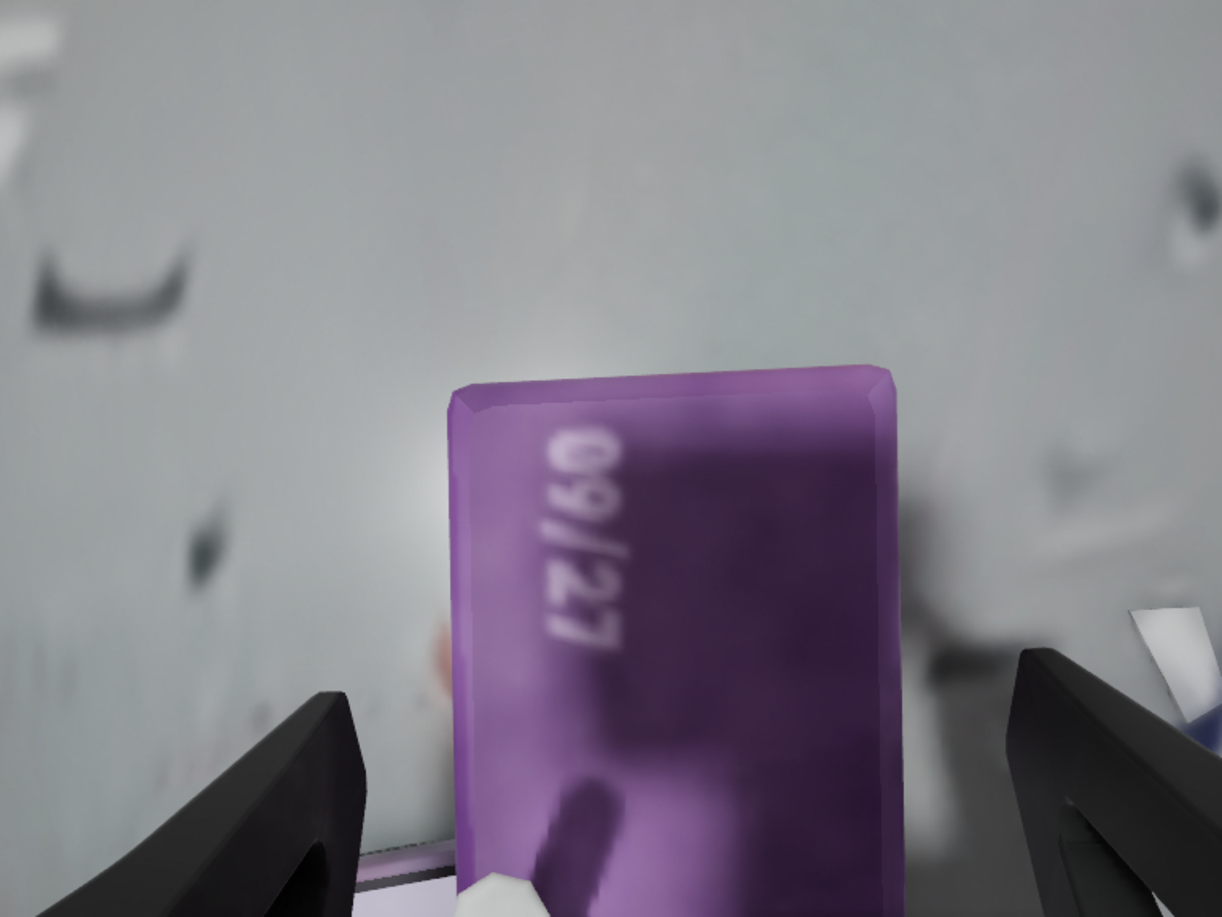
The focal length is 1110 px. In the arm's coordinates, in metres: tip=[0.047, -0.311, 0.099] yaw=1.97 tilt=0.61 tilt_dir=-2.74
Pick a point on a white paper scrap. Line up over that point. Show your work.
White paper scrap: at (1192, 671)
Where the gripper would land: (669, 634)
Gap right in the image ≈ 0.093 m
Gap up in the image ≈ -0.010 m
Image right, in the arm's axes = (cos(yaw), sin(yaw)) = (cos(1.97), sin(1.97)) = (-0.389, 0.921)
Image up, in the arm's axes = (-sin(yaw), cos(yaw)) = (-0.921, -0.389)
Move = gap right × image right + gap up × image up = 0.093 × (-0.389, 0.921) + (-0.010) × (-0.921, -0.389) = (-0.027, 0.090) m
Goal = tip + move = (0.047, -0.311) + (-0.027, 0.090) = (0.020, -0.221) m
Distance to move = √((-0.027)² + 0.090²) = 0.094 m
Lined up before the move (within 0.02 m)? 0.094 ≥ 0.02, so no
